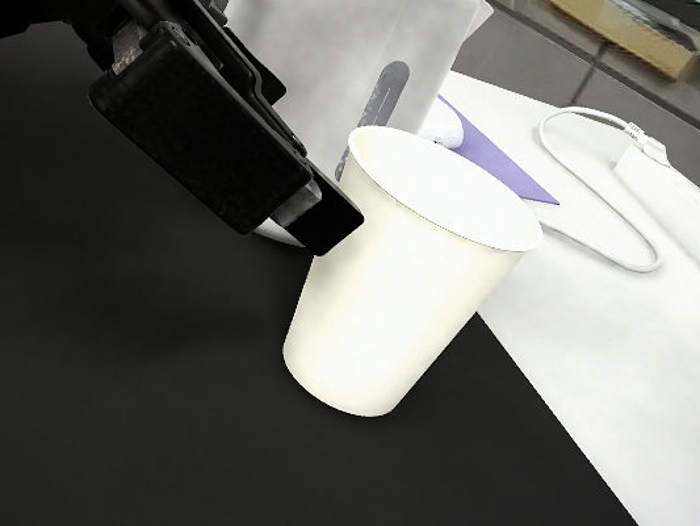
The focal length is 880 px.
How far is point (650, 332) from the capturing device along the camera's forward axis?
2.175 ft

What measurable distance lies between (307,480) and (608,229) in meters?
0.580

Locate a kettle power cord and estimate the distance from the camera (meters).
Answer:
[602,250], 0.744 meters

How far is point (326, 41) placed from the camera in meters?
0.433

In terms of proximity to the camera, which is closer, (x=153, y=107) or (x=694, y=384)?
(x=153, y=107)

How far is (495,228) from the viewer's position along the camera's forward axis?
0.398 meters

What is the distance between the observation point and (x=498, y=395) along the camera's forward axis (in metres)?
0.459

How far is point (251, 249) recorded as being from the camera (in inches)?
18.58

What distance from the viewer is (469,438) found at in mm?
413

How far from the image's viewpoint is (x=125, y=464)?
307 mm

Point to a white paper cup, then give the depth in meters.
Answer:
(413,234), 0.333 meters

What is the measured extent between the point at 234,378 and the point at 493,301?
0.252 metres

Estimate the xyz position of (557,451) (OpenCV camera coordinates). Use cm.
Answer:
(10.4, 9.5, 43.7)

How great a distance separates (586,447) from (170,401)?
0.794ft

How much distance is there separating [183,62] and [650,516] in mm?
349

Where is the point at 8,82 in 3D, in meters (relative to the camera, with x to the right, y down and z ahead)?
(-0.194, -0.103, 0.505)

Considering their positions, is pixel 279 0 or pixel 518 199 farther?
pixel 279 0

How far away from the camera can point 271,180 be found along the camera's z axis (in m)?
0.241

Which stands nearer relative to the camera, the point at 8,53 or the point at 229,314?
the point at 229,314
